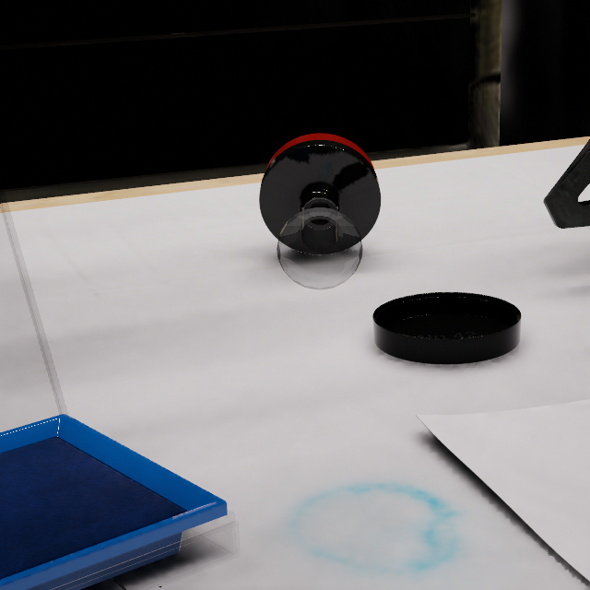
The depth of point (245, 206) is 0.756m.
Relative to point (395, 418), point (493, 226) is further back by 0.214m.
The range from the camera to the clear handled stamp at (301, 182) is 0.650m.
The black cap at (488, 328) is at a depth of 0.566m.
